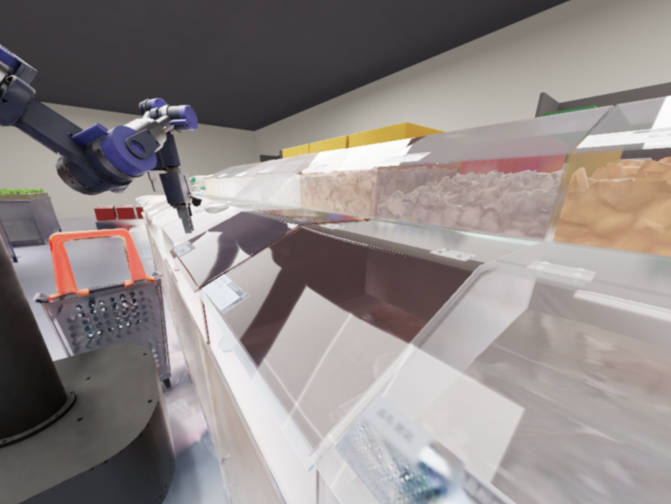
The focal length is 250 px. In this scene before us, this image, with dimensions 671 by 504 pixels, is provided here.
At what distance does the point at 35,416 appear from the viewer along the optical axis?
61.4 centimetres

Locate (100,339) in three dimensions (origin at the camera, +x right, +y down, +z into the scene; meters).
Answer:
(-0.980, 0.379, 1.006)

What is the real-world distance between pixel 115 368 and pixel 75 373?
12.0 centimetres

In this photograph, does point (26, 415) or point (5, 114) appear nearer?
point (5, 114)

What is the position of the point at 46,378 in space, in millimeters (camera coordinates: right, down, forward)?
(-780, 351, 640)

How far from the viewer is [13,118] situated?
1.155 ft

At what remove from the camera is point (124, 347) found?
0.965 metres

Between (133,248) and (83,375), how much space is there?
47.6 centimetres

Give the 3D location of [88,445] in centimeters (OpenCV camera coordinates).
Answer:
(-62.0, 49.1, 58.0)

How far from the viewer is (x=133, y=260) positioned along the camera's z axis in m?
1.022

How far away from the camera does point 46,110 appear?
1.297ft

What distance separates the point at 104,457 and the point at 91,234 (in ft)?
2.402

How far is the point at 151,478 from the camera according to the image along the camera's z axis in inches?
25.40

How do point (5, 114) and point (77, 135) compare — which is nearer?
point (5, 114)

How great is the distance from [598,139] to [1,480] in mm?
1250

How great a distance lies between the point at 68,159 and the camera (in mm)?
436

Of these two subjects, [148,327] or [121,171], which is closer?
[121,171]

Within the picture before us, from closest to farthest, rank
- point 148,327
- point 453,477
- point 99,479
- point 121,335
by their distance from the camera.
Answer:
point 453,477 → point 99,479 → point 121,335 → point 148,327

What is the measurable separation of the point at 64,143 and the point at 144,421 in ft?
2.264

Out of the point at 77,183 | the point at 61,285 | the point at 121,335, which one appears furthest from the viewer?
the point at 121,335

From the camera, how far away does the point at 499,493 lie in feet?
0.346

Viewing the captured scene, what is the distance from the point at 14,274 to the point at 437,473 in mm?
975

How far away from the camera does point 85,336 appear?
97.0cm
